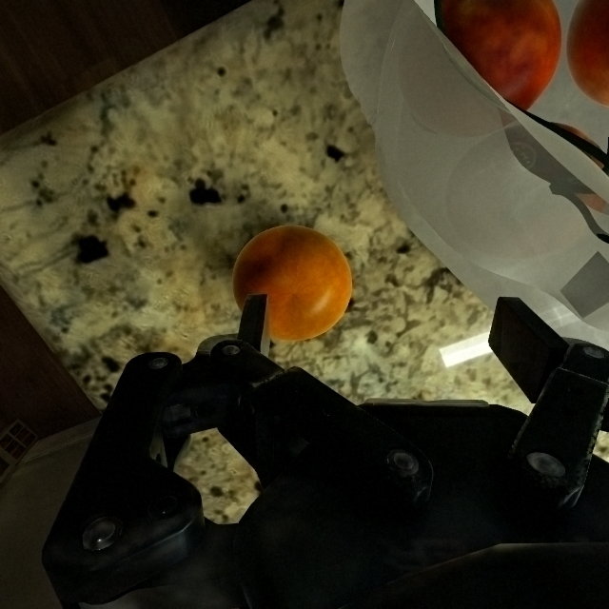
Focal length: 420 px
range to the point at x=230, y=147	228 mm.
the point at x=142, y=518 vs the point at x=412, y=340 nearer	The point at x=142, y=518.
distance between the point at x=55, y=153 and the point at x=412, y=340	239 mm.
